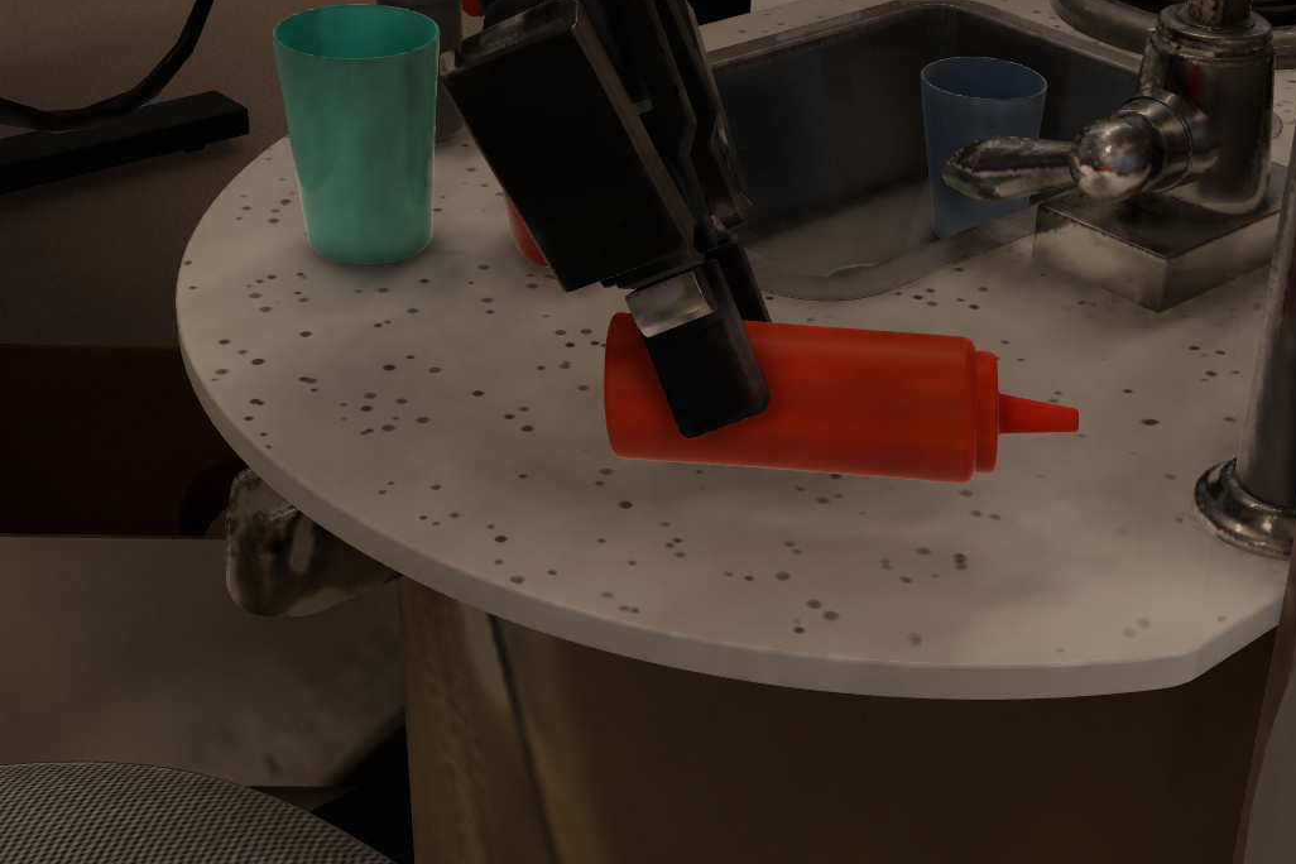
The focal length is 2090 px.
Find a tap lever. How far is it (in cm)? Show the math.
Position in the image: (1147, 128)
Opposite edges: (961, 192), (1185, 136)
Size in the image = √((1185 − 961)² + (192 − 136)²) = 231 px
True size ≈ 7.2 cm
Depth = focal length × true size ÷ size in the image = 2090 × 7.2 ÷ 231 = 65.1 cm
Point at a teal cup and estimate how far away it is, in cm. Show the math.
Position in the image: (340, 72)
Opposite edges: (355, 4), (355, 264)
Size in the image = 264 − 4 = 260 px
True size ≈ 7.9 cm
Depth = focal length × true size ÷ size in the image = 2090 × 7.9 ÷ 260 = 63.5 cm
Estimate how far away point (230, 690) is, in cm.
117.3
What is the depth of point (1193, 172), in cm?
62.7
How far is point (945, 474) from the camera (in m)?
0.488
